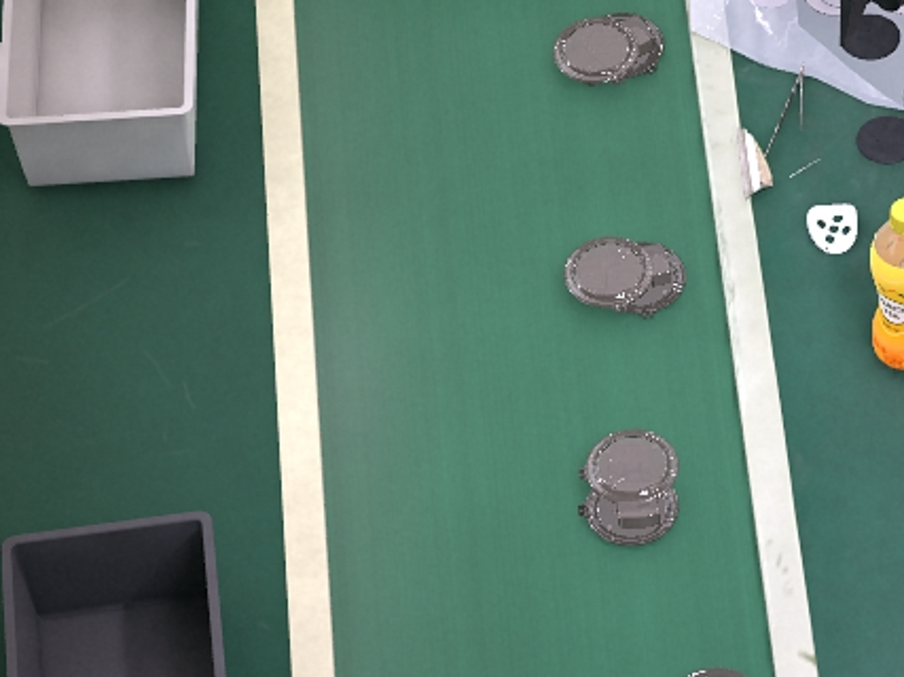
From this photo, how wide is the grey-brown metallic component at column 617, row 474? Tell me briefly.
Answer:
Edge to edge, the grey-brown metallic component at column 617, row 474 spans 0.09 m.
please estimate depth for the grey-brown metallic component at column 617, row 474
Tell me briefly.
Answer:
The grey-brown metallic component at column 617, row 474 sits 4.21 m from the camera.
